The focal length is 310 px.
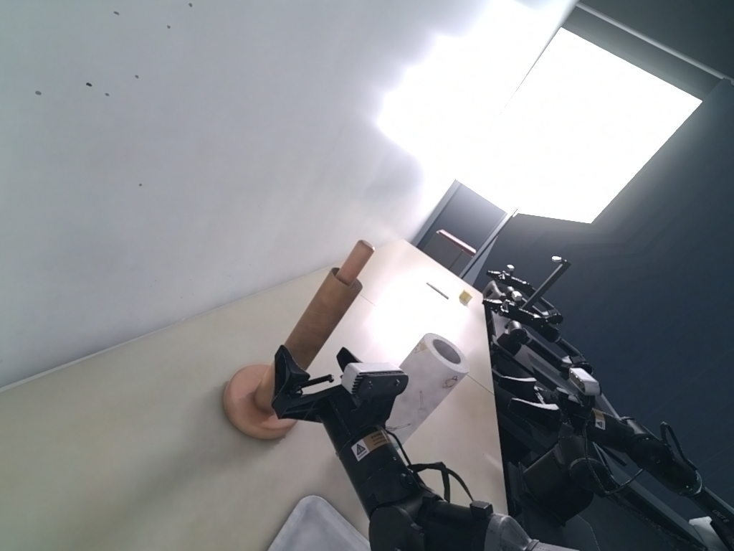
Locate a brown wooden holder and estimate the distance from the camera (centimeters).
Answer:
[258,427], 44.4 centimeters

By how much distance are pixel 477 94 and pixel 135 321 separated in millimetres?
1572

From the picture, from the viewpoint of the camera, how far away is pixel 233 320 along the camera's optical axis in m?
0.624

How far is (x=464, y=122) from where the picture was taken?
1.559m

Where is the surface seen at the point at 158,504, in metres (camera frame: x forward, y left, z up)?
(0.332, 0.227, -0.249)

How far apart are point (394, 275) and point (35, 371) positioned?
3.991ft

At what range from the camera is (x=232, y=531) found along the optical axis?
34.8 centimetres

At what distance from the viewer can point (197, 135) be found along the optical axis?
35.1 centimetres

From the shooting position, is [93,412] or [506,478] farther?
[506,478]

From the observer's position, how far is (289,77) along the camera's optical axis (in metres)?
0.411

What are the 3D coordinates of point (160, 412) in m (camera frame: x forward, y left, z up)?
(0.409, 0.275, -0.183)

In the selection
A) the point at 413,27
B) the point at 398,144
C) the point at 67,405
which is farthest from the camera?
the point at 398,144

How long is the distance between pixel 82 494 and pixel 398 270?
134.7 cm

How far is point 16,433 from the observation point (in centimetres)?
31.8

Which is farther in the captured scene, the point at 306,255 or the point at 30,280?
the point at 306,255

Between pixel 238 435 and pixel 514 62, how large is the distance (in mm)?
2098

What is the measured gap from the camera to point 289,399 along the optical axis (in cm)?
32.7

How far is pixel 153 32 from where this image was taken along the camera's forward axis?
25.8 cm

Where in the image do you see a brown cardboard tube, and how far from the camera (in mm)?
[307, 341], 424 mm
